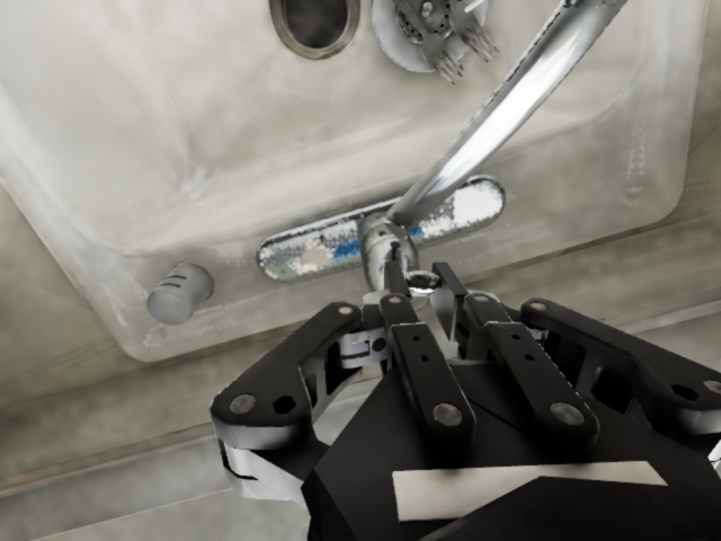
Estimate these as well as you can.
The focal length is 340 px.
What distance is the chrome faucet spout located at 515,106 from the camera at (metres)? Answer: From the lens, the chrome faucet spout located at 515,106 is about 0.196 m away.
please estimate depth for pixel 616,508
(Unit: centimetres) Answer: Pixel 616,508 has a depth from the camera of 3.7 cm.
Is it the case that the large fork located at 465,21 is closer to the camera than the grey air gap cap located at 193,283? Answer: No
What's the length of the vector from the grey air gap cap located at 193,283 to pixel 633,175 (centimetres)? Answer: The grey air gap cap located at 193,283 and pixel 633,175 are 44.5 cm apart.
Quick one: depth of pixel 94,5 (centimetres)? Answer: Seen from the camera, pixel 94,5 lies at a depth of 39.3 cm.
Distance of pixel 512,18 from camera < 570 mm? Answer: Yes
